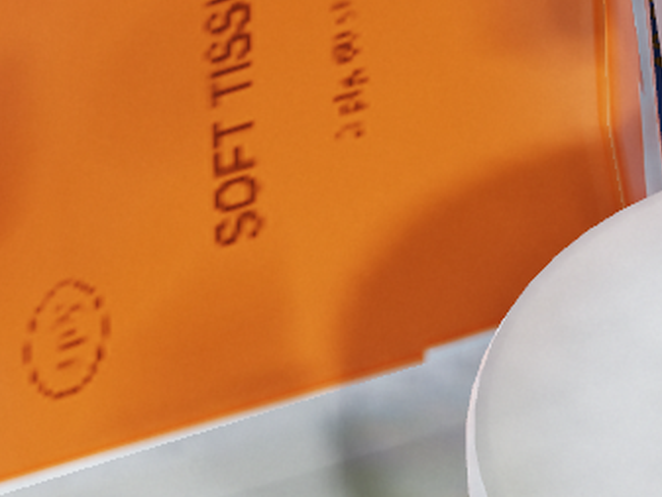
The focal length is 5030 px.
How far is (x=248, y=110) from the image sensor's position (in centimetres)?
62.3

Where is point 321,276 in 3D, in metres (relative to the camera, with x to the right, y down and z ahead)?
(-0.001, 0.003, 0.600)

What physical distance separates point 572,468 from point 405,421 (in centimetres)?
6.8

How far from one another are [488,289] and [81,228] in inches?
2.29

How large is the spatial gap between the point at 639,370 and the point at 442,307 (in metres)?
0.06

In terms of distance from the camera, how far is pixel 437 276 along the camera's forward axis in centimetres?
59.4

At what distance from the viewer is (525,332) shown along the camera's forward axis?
539mm

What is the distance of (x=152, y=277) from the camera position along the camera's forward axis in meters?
0.61

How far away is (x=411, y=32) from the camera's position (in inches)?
24.45

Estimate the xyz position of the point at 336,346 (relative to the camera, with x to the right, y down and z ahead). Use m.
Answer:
(0.001, 0.012, 0.592)

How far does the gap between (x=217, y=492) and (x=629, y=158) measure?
0.06 m

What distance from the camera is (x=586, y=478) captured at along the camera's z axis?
0.52m

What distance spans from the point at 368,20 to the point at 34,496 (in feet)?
0.25

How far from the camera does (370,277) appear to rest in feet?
1.96

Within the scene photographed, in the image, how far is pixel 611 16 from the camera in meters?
0.61

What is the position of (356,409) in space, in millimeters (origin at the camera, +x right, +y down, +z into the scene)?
(3, 19, 590)

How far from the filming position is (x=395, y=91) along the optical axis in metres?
0.61
